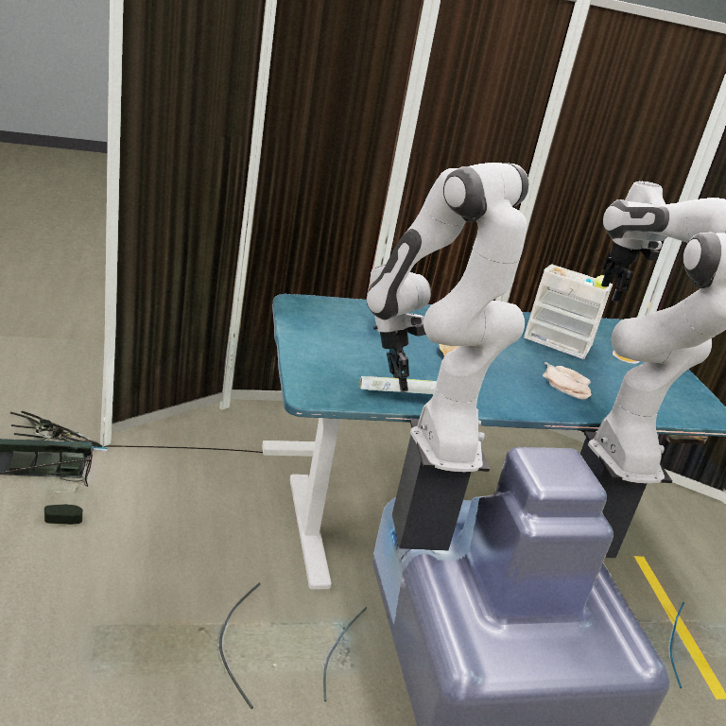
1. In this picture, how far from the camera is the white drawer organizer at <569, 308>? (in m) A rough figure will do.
About 2.7 m.
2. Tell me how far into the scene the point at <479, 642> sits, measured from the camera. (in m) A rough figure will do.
Approximately 2.0 m.
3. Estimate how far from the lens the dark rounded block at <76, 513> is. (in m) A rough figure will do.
About 2.7 m from the camera.
